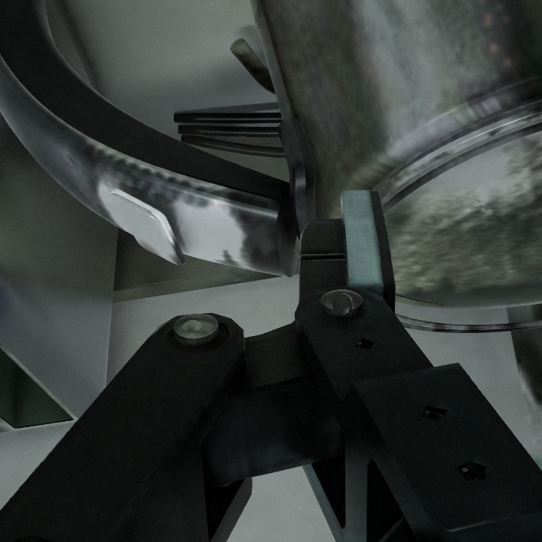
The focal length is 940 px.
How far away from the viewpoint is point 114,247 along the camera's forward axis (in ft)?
1.833

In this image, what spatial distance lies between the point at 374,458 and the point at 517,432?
17.84 inches

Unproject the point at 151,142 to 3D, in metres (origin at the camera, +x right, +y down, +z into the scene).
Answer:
(-0.028, -0.030, 0.220)

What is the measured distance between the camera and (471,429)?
0.090 metres

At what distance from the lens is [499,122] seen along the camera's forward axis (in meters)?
0.167

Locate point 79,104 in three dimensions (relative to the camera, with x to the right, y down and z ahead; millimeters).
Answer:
(-46, -40, 227)

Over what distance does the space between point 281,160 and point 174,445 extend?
1.655 ft

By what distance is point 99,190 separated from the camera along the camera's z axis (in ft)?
0.726

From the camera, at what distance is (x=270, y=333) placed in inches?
4.86

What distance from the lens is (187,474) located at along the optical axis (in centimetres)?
10.1

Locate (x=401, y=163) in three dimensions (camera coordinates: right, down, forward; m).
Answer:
(0.025, -0.021, 0.182)

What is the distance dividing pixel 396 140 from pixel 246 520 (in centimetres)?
38.1

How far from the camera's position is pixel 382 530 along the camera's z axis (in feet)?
0.332

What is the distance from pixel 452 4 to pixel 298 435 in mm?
94

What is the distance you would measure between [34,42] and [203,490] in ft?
0.549

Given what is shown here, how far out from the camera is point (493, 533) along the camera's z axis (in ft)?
0.244

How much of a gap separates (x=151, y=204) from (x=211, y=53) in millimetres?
334

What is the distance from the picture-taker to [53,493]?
0.090 m
